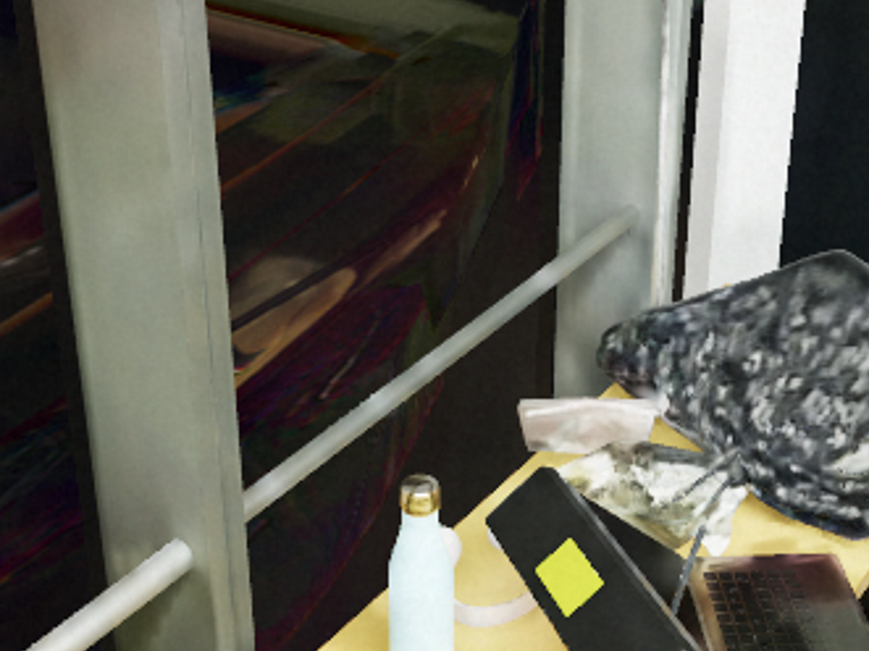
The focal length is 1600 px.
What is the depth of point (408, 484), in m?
1.63
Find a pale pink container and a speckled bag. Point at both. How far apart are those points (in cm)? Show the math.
Pale pink container: at (568, 431), depth ≈ 212.3 cm
Speckled bag: at (809, 408), depth ≈ 196.9 cm
Offset across the image ≈ 28.0 cm
Depth offset = 212.3 − 196.9 = 15.4 cm
Total distance = √(offset across the image² + depth offset²) = √(28.0² + 15.4²) = 32.0 cm
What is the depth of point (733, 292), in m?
2.28
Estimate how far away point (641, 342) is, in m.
2.23
